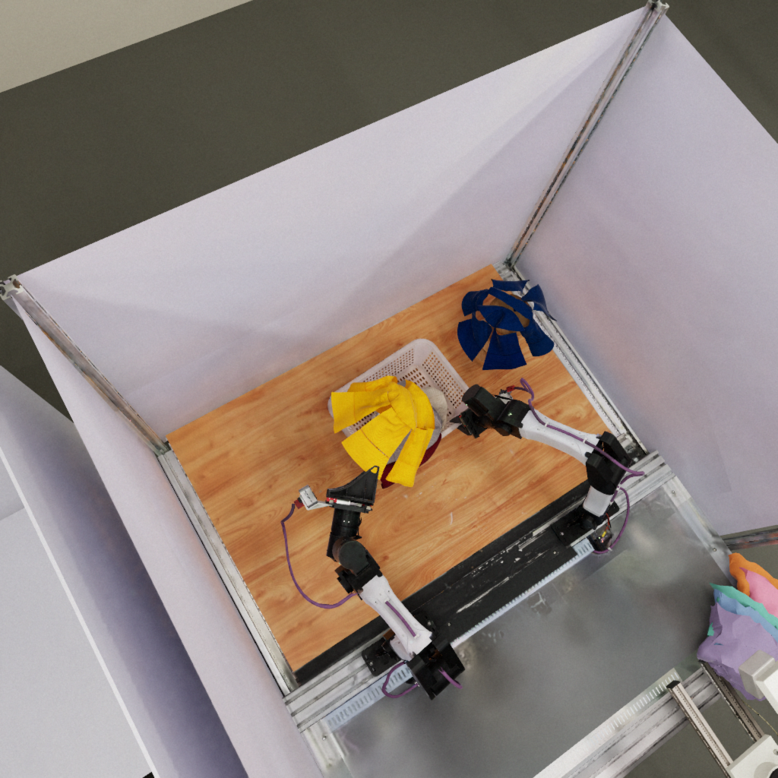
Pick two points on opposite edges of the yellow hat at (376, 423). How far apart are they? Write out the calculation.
Real span ≈ 23.5 cm
Edges: (332, 409), (429, 441)
Span in pixels = √((429 − 332)² + (441 − 409)²) = 102 px
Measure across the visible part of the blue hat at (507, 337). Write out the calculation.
Real span ≈ 24.2 cm
Edges: (507, 281), (507, 369)
Span in pixels = 369 − 281 = 88 px
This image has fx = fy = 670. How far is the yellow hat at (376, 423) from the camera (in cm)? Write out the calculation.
Distance from the camera = focal length × real span ÷ span in pixels = 670 × 23.5 ÷ 102 = 154.4 cm
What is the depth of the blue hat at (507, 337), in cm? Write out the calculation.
Distance from the camera = focal length × real span ÷ span in pixels = 670 × 24.2 ÷ 88 = 184.2 cm
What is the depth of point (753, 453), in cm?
161.9
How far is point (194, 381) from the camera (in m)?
1.616
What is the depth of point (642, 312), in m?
1.722
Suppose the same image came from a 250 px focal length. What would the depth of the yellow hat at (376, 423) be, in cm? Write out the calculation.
Distance from the camera = focal length × real span ÷ span in pixels = 250 × 23.5 ÷ 102 = 57.6 cm
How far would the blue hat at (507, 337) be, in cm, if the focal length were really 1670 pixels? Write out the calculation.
Distance from the camera = focal length × real span ÷ span in pixels = 1670 × 24.2 ÷ 88 = 459.2 cm
